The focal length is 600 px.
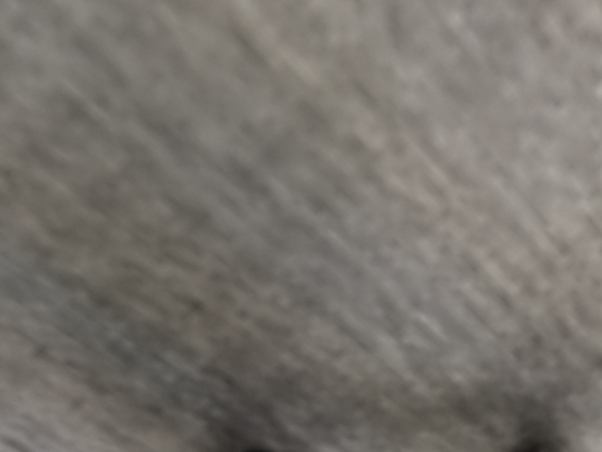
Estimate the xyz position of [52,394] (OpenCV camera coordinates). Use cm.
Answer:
(-4.4, 3.1, 11.3)

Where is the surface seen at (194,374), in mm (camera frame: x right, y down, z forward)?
(-18, 28, 110)

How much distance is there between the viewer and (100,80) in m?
0.088

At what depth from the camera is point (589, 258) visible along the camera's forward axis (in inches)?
3.78

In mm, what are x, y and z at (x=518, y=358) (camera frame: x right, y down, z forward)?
(40, 25, 104)

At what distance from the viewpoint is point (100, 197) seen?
95 mm

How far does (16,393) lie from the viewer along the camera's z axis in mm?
113

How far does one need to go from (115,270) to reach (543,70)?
0.237 feet

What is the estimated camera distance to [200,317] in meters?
0.104

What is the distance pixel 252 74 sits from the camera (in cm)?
8.6

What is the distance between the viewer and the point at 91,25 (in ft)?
0.279

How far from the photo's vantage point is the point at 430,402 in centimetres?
10.9

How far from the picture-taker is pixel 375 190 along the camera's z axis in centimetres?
9.3
